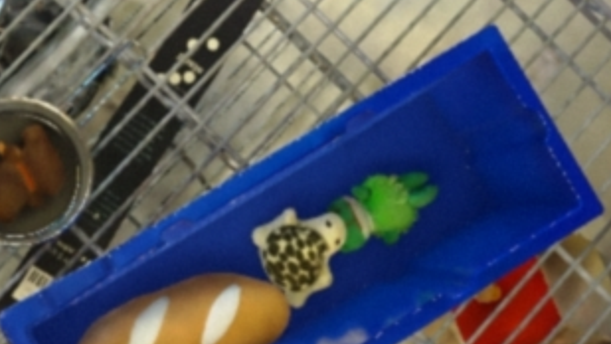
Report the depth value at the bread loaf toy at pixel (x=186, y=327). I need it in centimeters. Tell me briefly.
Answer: Looks like 102.3 centimetres.
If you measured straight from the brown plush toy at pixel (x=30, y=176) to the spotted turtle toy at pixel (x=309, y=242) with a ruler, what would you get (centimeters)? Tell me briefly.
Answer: Looks like 19.0 centimetres.
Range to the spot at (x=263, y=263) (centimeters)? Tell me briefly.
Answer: About 108.5 centimetres from the camera.
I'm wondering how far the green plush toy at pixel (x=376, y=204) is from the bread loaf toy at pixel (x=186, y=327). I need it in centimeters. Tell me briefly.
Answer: About 15.9 centimetres, straight-line.
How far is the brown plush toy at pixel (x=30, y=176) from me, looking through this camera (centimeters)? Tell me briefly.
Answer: Close to 105.1 centimetres.
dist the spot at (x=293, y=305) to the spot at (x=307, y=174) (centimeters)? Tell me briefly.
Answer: Around 9.0 centimetres, point to point.
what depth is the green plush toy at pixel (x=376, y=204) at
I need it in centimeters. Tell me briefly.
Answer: Maybe 108.7 centimetres.
